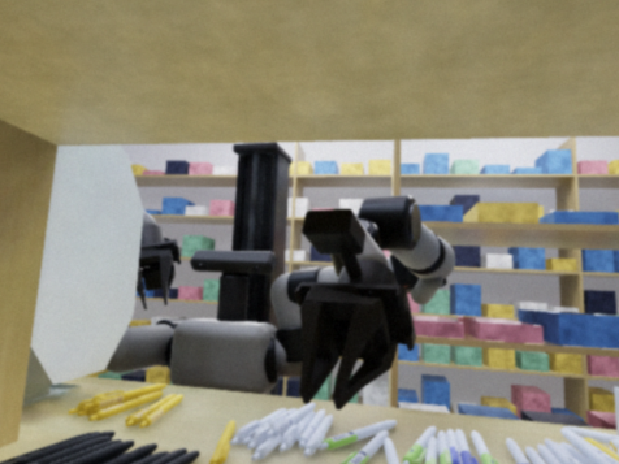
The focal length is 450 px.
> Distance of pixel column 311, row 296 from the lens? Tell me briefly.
Estimated at 0.404 m.
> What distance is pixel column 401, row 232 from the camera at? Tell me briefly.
Approximately 0.504 m.
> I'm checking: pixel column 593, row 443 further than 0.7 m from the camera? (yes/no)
no
